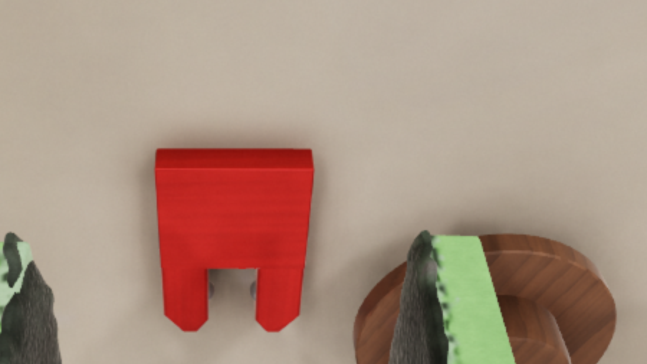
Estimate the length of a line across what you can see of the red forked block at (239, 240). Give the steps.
Actual size: about 2.2 cm
Edges: (158, 240), (307, 240)
Size in the image = 307 - 158 = 149 px
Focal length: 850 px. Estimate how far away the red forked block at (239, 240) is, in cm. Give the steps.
Distance = focal length * actual size / size in the image = 850 * 2.2 / 149 = 12.6 cm
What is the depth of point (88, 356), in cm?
15.0
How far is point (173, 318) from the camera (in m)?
0.135
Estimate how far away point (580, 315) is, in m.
0.125
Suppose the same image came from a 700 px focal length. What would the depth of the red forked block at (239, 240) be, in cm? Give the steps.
Distance = focal length * actual size / size in the image = 700 * 2.2 / 149 = 10.3 cm
